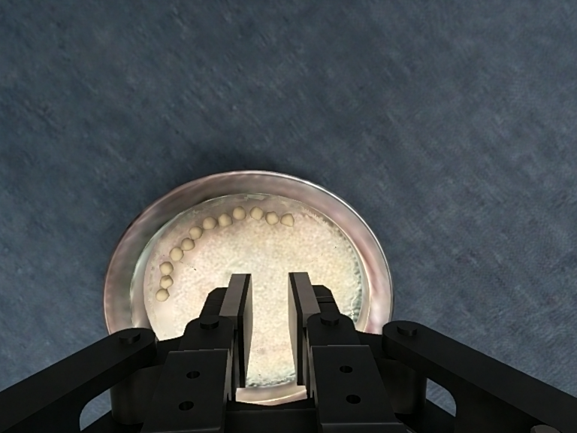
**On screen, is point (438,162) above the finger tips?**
Yes.

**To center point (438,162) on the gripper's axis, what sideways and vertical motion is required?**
In the gripper frame, pointing the fingers straight at point (438,162) calls for a shift of 9.0 centimetres to the right and 4.0 centimetres up.

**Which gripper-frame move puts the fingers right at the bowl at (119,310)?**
Roughly 7.1 centimetres to the left, 2.5 centimetres down and 5.5 centimetres forward.

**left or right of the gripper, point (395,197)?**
Easy: right.

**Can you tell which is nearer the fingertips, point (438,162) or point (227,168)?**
Looks like point (227,168).

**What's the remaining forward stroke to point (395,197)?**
9.1 centimetres more.

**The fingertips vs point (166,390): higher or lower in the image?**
The fingertips are higher in the image.

